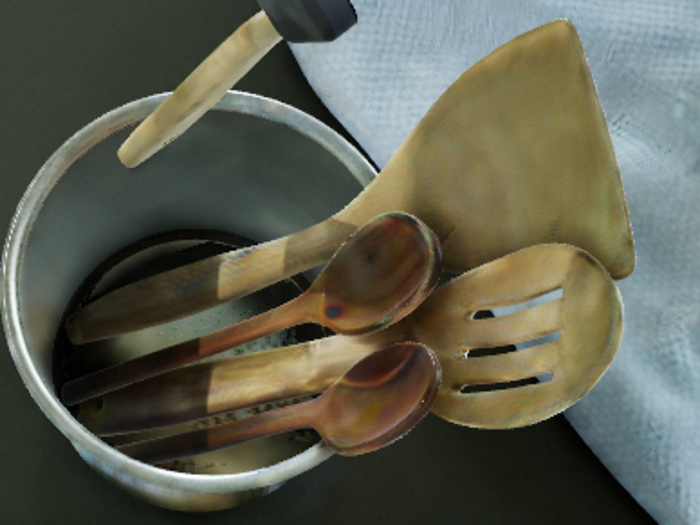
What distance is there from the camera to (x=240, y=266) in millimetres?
632

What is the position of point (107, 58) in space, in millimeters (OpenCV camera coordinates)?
(-110, -93, 762)

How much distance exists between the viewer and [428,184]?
569 mm

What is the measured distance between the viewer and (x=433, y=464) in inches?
28.81

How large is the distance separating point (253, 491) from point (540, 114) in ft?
0.696

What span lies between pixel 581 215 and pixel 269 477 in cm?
14.3

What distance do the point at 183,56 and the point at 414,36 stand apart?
10.7 centimetres

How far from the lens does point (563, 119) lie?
0.520 meters

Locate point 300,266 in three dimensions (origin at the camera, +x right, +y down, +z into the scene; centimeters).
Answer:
(-1.8, 0.1, 61.2)

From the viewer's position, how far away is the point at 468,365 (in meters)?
0.547

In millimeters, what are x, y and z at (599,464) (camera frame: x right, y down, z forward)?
(115, 93, 741)

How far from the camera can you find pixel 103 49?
2.504ft

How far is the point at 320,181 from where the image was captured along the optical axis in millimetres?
632

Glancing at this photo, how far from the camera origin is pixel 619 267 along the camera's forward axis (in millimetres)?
505

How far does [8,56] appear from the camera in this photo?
0.757 meters
